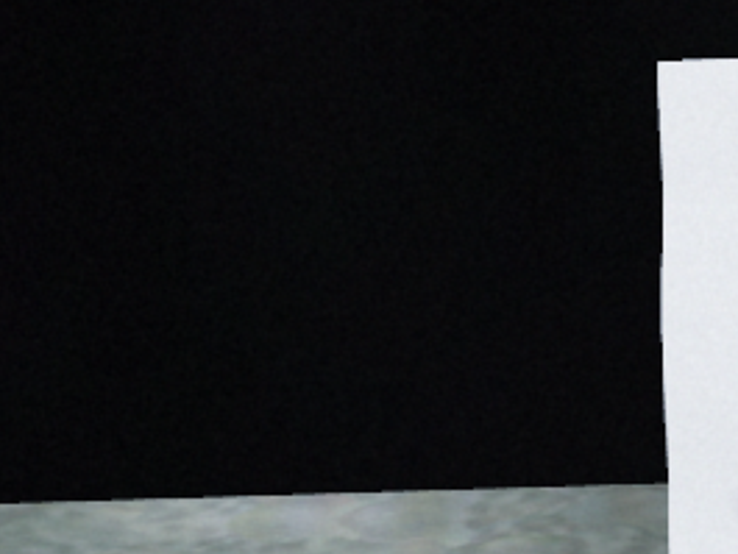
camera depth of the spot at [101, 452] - 3.94 m
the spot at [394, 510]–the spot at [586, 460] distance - 0.30 m
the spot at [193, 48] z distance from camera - 3.86 m
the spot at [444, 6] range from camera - 3.86 m
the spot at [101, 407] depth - 3.94 m
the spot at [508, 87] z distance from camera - 3.87 m
